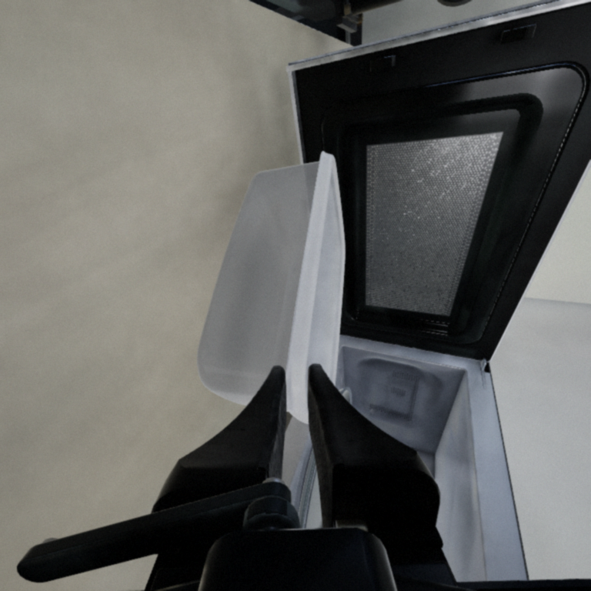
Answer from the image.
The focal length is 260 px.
1. Estimate how far from the lens the spot at (548,196) is.
A: 13 centimeters B: 22 centimeters
B
2. Report the point-to-point distance between the spot at (465,423) and the spot at (548,196).
A: 27 centimeters B: 18 centimeters
A
3. How much distance separates the camera from the spot at (155,472)?
A: 12 centimeters B: 18 centimeters
B
4. Identify whichever of the spot at (465,423) and the spot at (388,66) lies farther from the camera.
A: the spot at (388,66) B: the spot at (465,423)
B
